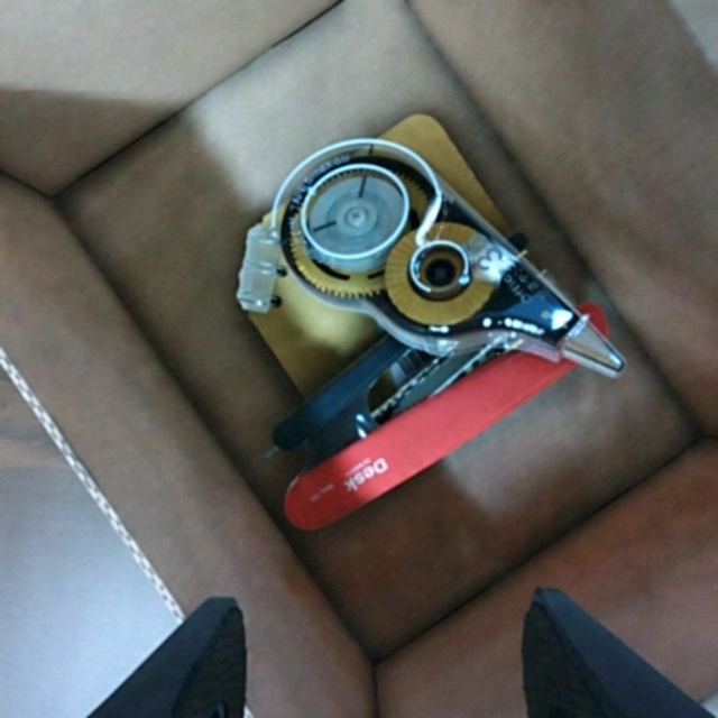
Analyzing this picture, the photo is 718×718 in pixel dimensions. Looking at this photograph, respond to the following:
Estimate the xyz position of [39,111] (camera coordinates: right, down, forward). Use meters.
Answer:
(-0.081, -0.063, 0.173)

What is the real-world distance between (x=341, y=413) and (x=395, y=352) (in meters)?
0.022

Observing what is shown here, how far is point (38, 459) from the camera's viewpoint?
218 mm

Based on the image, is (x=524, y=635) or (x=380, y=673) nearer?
(x=524, y=635)

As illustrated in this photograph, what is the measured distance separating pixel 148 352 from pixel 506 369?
0.107 metres

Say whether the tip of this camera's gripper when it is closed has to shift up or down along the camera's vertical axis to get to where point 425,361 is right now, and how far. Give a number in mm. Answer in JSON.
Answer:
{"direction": "up", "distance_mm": 37}

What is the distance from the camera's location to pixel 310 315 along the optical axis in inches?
8.00

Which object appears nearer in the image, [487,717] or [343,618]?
[487,717]

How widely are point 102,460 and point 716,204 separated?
0.134 metres

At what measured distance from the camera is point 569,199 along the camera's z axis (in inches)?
7.89

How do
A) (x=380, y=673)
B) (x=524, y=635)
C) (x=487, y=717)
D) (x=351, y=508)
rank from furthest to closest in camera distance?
1. (x=380, y=673)
2. (x=351, y=508)
3. (x=487, y=717)
4. (x=524, y=635)

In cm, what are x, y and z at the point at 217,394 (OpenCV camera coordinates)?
(-4.5, 1.1, 21.6)

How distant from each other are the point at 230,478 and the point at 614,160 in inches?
5.34

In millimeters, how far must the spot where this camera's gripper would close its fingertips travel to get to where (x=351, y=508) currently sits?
85

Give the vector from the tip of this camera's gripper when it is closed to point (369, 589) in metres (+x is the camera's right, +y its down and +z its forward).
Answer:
(0.000, 0.035, 0.120)

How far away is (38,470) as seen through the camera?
21.8 cm

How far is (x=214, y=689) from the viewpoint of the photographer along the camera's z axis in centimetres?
7.8

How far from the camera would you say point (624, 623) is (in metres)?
0.154

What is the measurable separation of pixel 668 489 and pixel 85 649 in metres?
0.187

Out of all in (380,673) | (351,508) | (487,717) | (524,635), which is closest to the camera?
(524,635)

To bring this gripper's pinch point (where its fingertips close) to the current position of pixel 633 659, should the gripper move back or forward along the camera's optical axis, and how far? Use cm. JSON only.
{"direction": "back", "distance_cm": 2.5}

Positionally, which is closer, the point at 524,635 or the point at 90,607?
the point at 524,635

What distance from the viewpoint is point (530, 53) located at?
17.0 cm

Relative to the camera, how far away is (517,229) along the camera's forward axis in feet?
0.714

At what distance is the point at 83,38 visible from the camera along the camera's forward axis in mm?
159

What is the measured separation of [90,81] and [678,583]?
188 mm

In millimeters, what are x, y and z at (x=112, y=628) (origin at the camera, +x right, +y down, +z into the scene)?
(-79, 86, 218)
